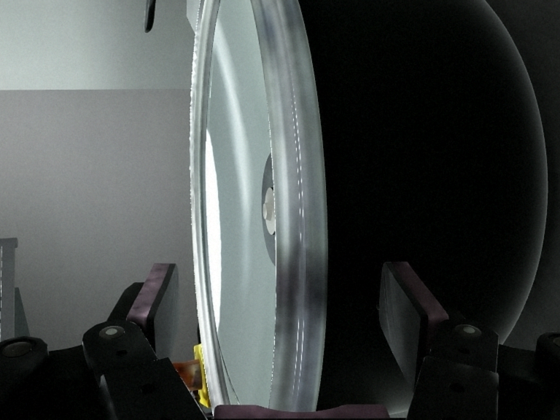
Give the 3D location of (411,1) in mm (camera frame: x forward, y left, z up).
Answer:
(182, -46, 73)

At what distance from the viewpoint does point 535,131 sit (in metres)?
0.185

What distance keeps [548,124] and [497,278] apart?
0.224 feet

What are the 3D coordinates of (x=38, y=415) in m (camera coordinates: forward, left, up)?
(0.099, 0.048, -0.041)

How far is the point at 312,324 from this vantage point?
13.8cm

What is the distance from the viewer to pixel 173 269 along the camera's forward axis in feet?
0.467

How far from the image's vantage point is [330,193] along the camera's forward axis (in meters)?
0.154

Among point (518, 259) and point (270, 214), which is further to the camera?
point (270, 214)

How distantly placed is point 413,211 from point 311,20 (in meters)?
0.069

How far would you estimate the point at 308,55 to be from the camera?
14.3 cm

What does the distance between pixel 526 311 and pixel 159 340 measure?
0.548 ft

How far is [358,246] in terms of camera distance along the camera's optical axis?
0.522ft

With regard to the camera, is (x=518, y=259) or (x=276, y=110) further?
(x=518, y=259)

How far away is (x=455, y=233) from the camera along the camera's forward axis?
0.557 feet

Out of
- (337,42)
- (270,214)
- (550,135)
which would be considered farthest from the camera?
(270,214)

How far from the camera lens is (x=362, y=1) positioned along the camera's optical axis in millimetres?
175

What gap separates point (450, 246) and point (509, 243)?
0.024 metres
